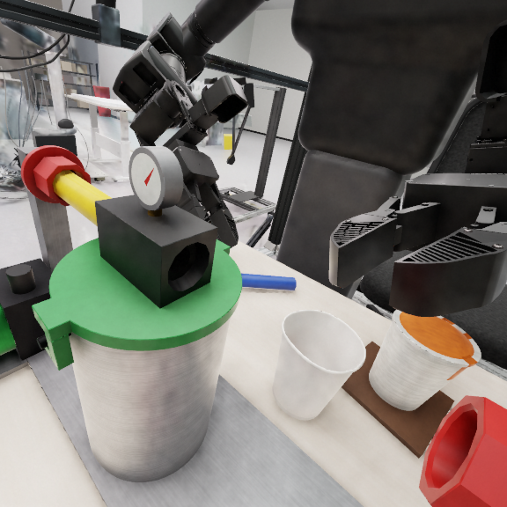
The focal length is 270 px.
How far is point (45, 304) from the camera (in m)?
0.134
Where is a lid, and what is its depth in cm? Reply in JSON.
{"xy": [177, 284], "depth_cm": 15.3}
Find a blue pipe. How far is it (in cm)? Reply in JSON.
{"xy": [253, 279], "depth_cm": 43.9}
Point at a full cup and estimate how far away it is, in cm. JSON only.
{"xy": [407, 345], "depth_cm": 25.9}
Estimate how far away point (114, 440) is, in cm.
17.8
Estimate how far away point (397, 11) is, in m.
0.345
